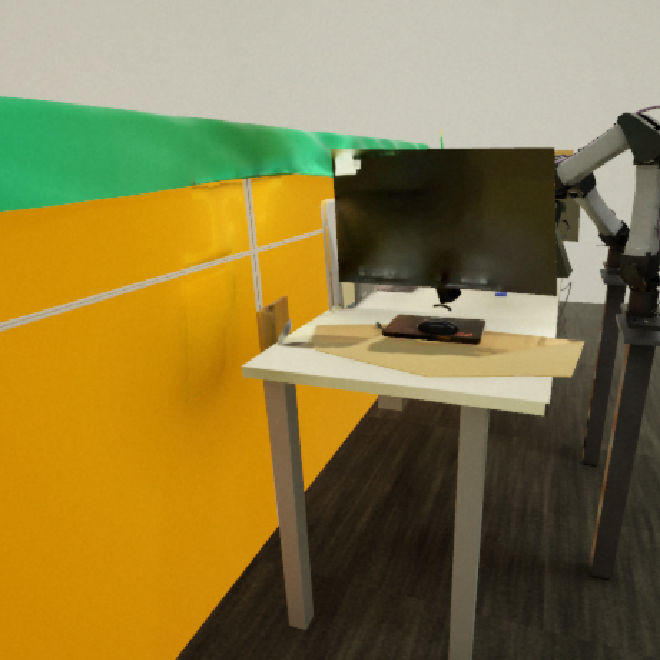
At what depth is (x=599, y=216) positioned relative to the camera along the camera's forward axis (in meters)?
1.603

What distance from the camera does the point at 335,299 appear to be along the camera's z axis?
56.16 inches

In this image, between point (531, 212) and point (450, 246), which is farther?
point (450, 246)

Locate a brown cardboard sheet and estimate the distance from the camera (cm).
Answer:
(367, 344), 116.7 cm

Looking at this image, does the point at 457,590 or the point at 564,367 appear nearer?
the point at 564,367

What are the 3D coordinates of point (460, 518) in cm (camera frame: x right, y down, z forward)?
(26.6, 38.7, 101.9)

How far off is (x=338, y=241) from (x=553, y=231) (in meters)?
0.485

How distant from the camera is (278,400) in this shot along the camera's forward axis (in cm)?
111.1

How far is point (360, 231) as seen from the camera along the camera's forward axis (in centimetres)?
122.5

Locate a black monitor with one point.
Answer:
[454,214]

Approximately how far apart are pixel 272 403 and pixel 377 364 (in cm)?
24.7

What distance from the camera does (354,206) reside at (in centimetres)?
122.0

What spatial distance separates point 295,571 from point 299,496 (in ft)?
0.692

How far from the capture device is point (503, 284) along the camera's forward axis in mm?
1117

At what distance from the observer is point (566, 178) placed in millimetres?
1237

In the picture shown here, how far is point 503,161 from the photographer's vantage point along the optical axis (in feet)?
3.500

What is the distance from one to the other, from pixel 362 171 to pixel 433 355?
0.454 metres

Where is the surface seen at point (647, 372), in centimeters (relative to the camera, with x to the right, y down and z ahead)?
(76.2, 10.1, 117.6)

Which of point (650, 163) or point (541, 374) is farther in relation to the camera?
point (650, 163)
